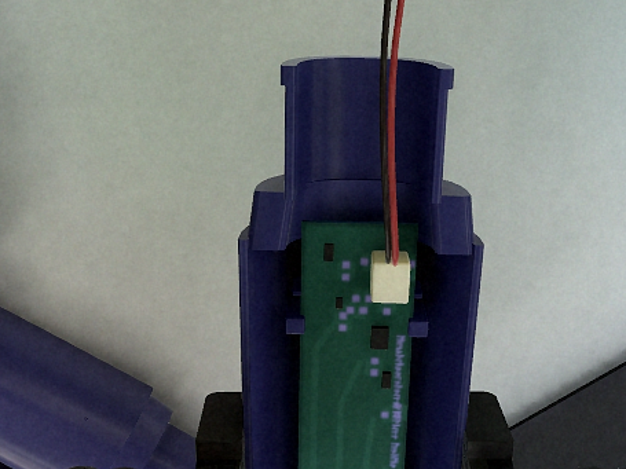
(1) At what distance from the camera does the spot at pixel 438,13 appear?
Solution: It's roughly 22.2 centimetres from the lens.
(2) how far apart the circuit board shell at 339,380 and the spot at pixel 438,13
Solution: I'd say 10.1 centimetres.
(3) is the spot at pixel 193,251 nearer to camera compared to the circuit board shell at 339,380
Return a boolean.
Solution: false
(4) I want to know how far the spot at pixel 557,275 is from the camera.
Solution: That's 24.1 centimetres.
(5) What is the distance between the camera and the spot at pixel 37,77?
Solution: Around 22.9 centimetres.
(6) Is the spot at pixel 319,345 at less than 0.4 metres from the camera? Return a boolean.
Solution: true
